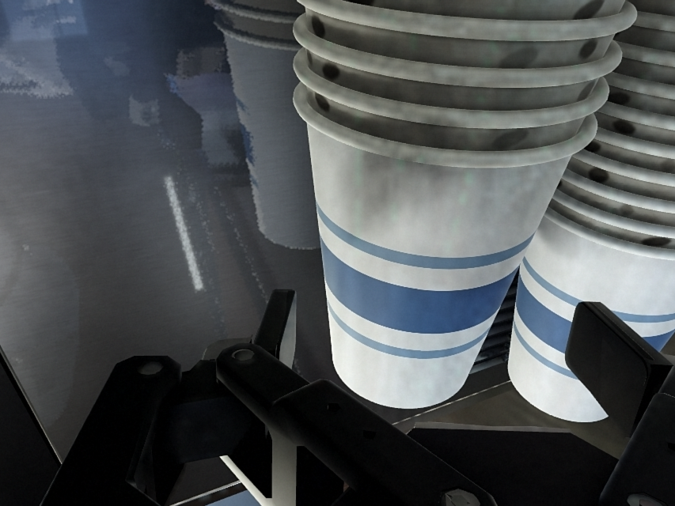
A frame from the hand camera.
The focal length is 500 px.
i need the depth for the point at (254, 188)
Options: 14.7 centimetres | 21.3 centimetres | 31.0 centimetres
21.3 centimetres
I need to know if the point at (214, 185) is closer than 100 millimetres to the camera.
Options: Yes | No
No
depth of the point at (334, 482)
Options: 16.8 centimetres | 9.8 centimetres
9.8 centimetres
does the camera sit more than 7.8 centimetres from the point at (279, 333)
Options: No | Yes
Yes
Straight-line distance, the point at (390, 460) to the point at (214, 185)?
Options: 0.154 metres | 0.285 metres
0.154 metres
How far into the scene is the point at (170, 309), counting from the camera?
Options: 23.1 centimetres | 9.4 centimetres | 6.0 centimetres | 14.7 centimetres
23.1 centimetres
